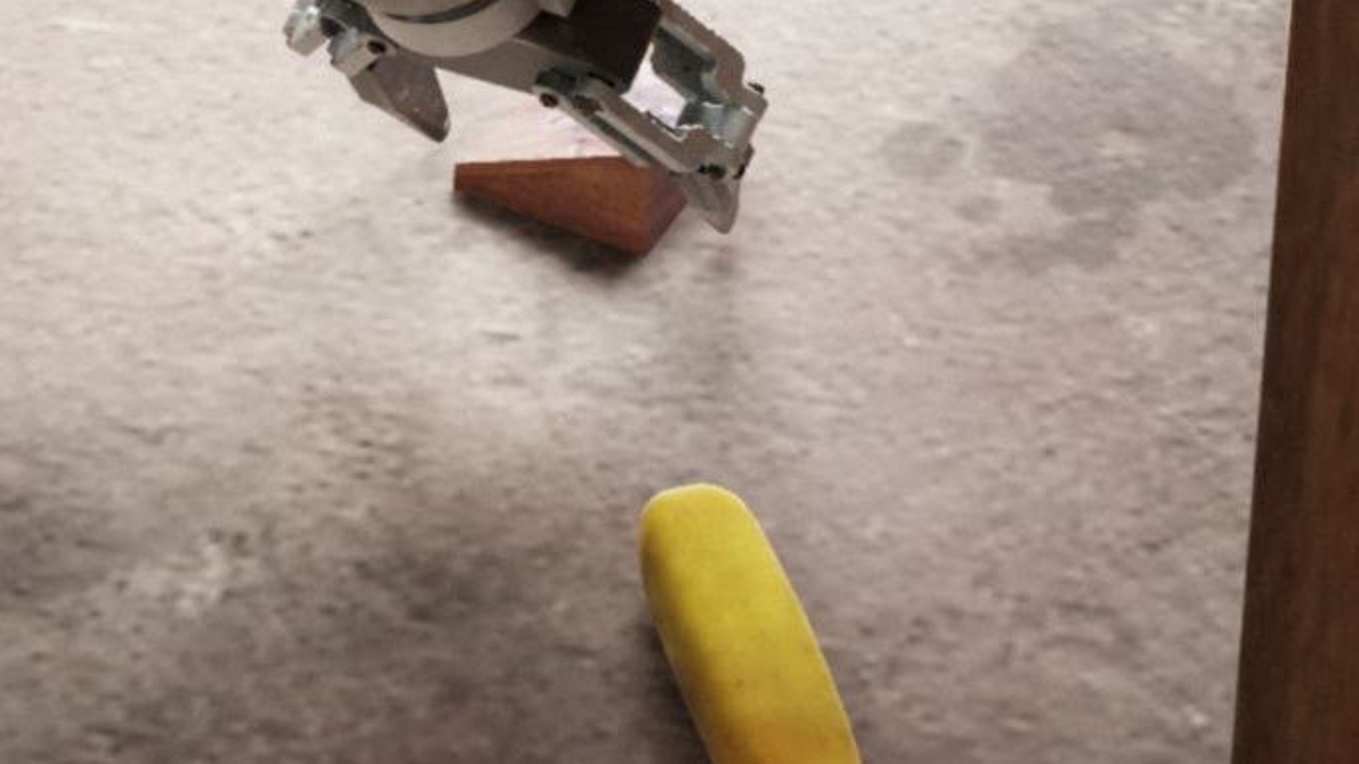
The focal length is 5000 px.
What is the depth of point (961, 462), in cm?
131.6
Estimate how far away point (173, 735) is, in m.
1.226
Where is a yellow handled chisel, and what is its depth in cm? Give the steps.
Pixel: (722, 610)
Edges: (677, 683), (812, 629)
Size in the image = sqrt((812 - 677)^2 + (683 - 629)^2) = 145 px
Physical size ≈ 3.7 cm
Distance = focal length * physical size / size in the image = 5000 * 3.7 / 145 = 127.6 cm
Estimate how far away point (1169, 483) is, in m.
1.310
